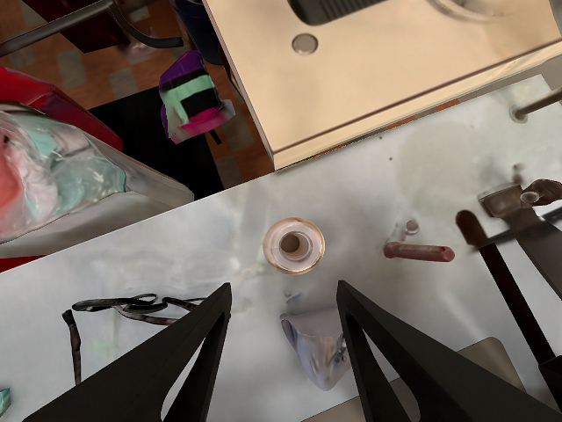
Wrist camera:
Q1. Looking at this photo, would you say the black looped strip seen at (140, 305) is nearer to the camera than the dark metal bobbin winder seen at (543, 251)? Return a boolean.
A1. true

Q2. Looking at this photo, would you say the beige thread cone seen at (291, 246) is nearer to the camera than point (427, 360)? Return a boolean.
A2. false

Q3. Looking at this photo, would you say point (359, 295) is nearer to the camera than the dull red spool pin seen at (435, 254)? Return a boolean.
A3. true

Q4. Looking at this photo, would you say point (533, 205) is nearer to the camera than point (213, 49)? Return a boolean.
A4. true

Q5. Looking at this photo, would you say point (346, 299) is nearer to the camera than point (171, 70)? Return a boolean.
A5. true

Q6. What's the distance between the dull red spool pin seen at (435, 254) and point (171, 70), in centimetres? No need to be exact.
A6. 74 centimeters

